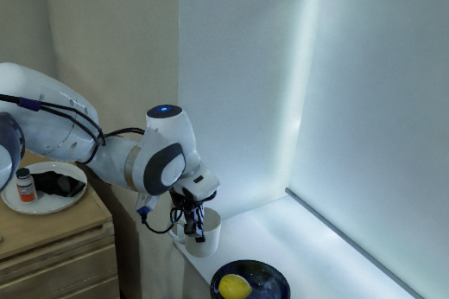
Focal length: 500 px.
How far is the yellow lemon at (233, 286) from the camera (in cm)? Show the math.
Actual span ≈ 6.7 cm
Edges: (224, 276), (243, 298)
Apparent span = sqrt((243 - 224)^2 + (298 - 276)^2) = 29 px
Depth = focal length * actual span / apparent span = 500 * 6.7 / 29 = 115.5 cm
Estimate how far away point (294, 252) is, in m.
1.33
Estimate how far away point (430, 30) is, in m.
0.95
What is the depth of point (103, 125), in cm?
164.0
